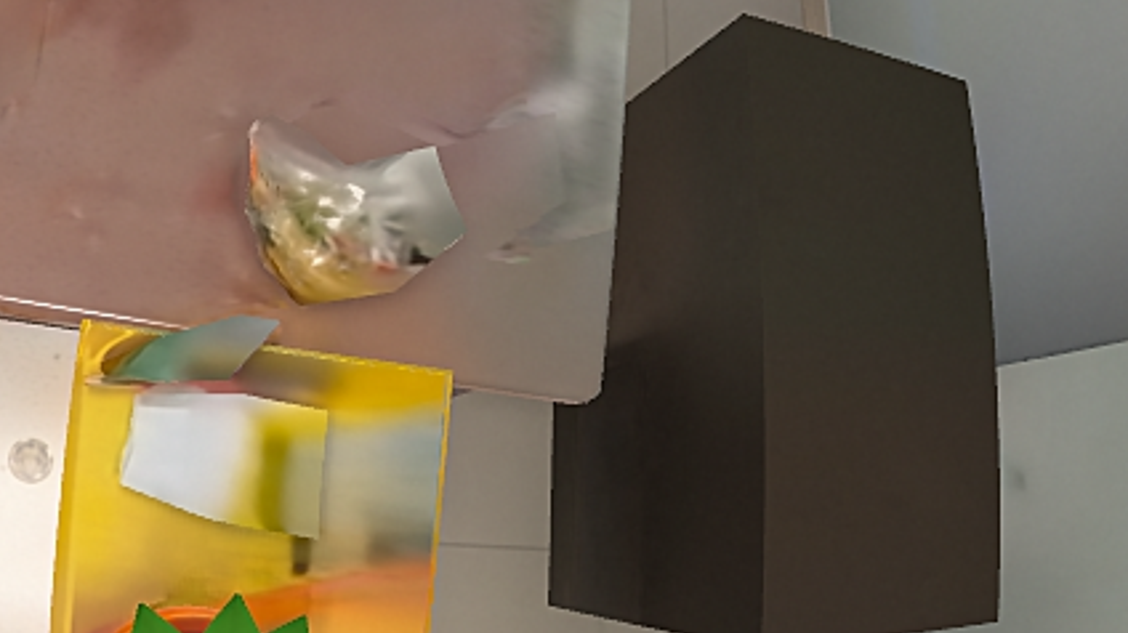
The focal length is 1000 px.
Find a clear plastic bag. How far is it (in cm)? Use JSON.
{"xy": [379, 219], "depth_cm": 103.5}
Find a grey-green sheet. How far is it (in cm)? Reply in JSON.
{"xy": [176, 357], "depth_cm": 84.9}
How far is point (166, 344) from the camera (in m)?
0.849
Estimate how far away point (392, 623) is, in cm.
88.3
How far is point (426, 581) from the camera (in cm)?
89.8
